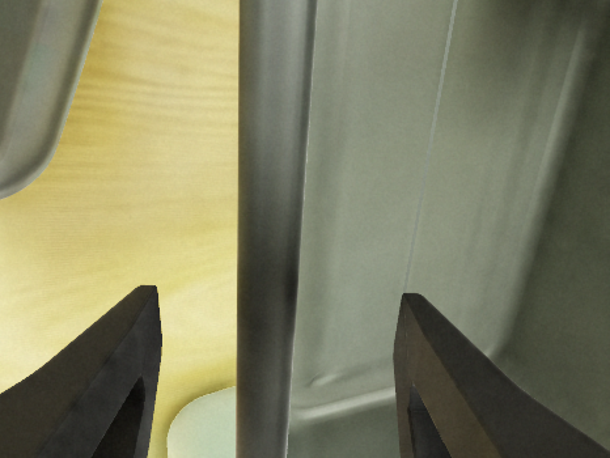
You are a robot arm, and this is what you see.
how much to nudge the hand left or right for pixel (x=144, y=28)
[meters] 0.068 meters left
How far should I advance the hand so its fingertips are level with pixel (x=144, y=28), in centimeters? 22.4 centimeters
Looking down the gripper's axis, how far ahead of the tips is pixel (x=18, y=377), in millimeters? 149 millimeters
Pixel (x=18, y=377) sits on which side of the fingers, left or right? left
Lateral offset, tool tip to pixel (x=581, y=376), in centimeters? 8.8 centimeters right
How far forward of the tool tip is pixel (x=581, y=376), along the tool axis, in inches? 2.2 inches
